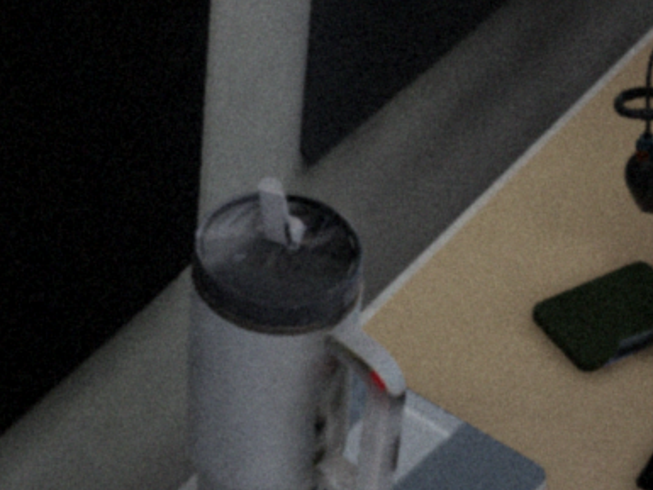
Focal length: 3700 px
<question>how about the spot at (290, 245), is it farther than 0.9 m from the camera</question>
<answer>yep</answer>
<question>distance from camera to the spot at (630, 280) (meters)? Round it.</question>
<answer>2.5 m</answer>
<question>If I drew a straight line from the spot at (290, 245) to the white tumbler at (285, 428), how long would it be (meters)? Round it.</question>
<answer>0.1 m</answer>
